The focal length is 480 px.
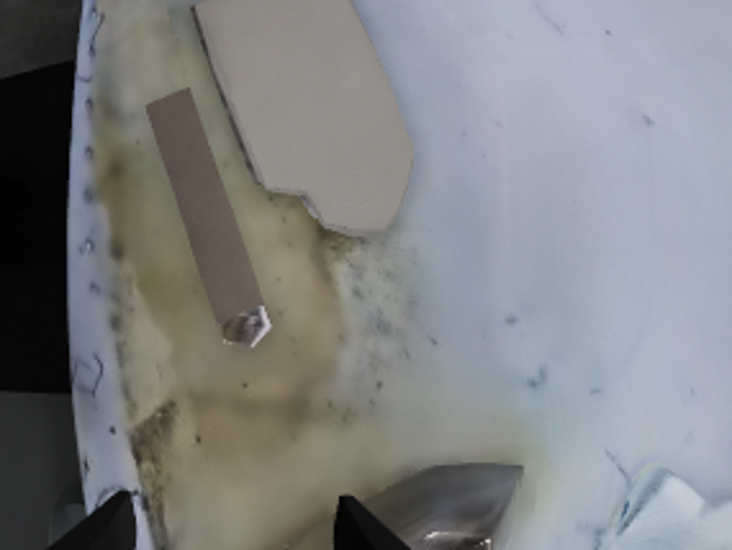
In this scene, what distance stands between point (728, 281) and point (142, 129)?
0.36 meters

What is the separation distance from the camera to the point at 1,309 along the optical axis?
64.5cm

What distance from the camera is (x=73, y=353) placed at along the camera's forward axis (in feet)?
0.69

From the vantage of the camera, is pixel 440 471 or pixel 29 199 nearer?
pixel 440 471

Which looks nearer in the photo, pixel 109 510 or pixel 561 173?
pixel 109 510

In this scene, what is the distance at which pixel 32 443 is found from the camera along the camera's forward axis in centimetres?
86.7

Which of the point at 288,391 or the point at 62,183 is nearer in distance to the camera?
the point at 288,391

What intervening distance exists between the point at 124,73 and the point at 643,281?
1.013 feet

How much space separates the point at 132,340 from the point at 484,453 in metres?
0.19

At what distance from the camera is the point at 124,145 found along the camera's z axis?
0.22 meters

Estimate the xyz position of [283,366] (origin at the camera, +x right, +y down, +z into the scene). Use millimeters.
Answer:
(-39, 44, 221)

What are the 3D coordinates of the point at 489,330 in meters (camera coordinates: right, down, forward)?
(0.063, 0.026, 0.234)

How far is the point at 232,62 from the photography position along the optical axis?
220 mm

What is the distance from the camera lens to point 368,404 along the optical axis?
225mm

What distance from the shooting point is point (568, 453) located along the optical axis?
23.7 cm

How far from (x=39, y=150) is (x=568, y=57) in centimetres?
80.0

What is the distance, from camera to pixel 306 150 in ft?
0.73
